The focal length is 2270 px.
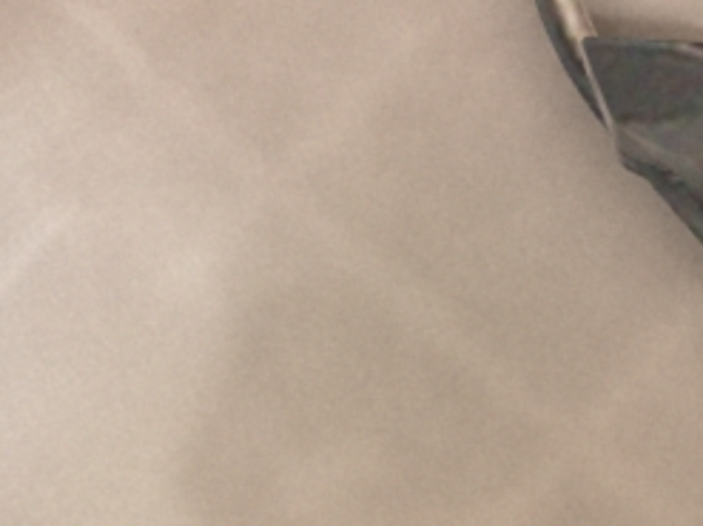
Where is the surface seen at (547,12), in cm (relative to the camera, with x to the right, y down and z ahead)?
(2.1, -2.7, 24.7)

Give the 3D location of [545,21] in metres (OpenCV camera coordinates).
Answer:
(0.021, -0.026, 0.247)

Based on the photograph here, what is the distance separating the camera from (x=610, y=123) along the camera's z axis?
0.237m

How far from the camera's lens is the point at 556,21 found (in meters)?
0.246

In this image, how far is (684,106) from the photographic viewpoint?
0.232 metres

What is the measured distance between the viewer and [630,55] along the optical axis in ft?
0.771

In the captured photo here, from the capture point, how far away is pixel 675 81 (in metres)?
0.233

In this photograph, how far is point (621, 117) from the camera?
0.765ft

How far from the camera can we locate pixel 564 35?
24.5 cm

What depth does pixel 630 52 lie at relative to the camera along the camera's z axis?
235 mm

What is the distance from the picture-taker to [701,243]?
23.5 cm
